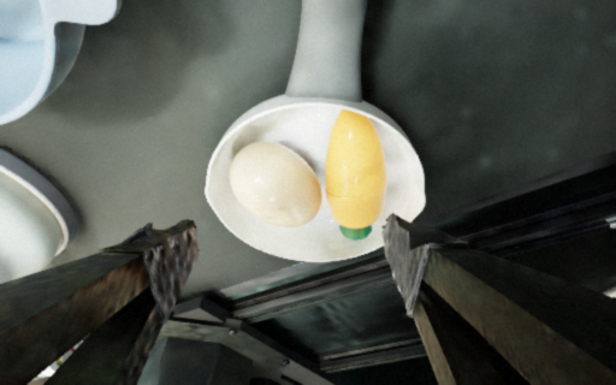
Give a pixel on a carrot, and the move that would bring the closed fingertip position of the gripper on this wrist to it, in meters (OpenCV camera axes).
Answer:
[366,184], offset (0.036, -0.015, 0.056)

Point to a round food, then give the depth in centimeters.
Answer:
(295, 188), 16.1 centimeters

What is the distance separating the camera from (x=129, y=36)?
14.8 centimetres

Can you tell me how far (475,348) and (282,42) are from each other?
0.461 feet

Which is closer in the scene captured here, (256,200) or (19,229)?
(256,200)

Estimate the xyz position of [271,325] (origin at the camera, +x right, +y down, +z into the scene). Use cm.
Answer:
(-4.3, 15.4, 36.4)

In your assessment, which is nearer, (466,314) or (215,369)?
(466,314)

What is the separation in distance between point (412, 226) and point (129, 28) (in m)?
0.152

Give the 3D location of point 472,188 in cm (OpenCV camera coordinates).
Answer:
(10.9, -0.3, 20.8)

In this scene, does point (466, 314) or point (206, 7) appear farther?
point (206, 7)

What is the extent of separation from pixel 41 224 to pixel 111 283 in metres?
0.192

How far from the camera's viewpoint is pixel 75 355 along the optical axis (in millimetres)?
73

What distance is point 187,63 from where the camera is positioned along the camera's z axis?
15.6 cm

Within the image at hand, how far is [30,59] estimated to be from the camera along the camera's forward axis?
141 mm

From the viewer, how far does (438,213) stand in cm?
22.6

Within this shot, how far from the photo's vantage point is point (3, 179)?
188mm

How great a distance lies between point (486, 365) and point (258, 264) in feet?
0.734

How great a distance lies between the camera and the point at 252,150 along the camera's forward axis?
16.0cm

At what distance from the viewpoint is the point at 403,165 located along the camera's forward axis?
18.0cm
